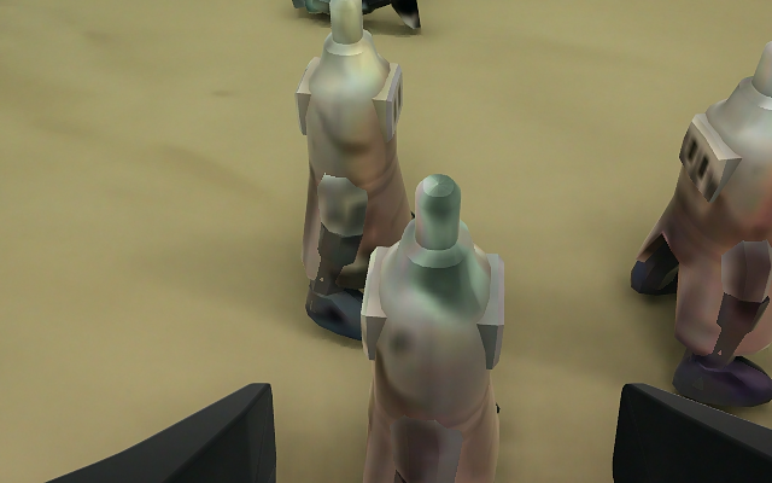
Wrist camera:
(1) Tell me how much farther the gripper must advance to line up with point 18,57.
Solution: 15.6 cm
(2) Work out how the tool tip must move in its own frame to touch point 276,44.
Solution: Left 4.3 cm / up 3.2 cm / forward 16.5 cm
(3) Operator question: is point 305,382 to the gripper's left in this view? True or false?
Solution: True
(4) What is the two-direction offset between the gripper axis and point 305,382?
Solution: Left 2.3 cm / down 1.6 cm
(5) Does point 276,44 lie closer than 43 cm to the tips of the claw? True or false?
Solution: True
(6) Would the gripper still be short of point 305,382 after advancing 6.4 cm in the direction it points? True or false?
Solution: False
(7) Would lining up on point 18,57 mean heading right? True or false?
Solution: False
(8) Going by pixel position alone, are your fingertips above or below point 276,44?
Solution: Below
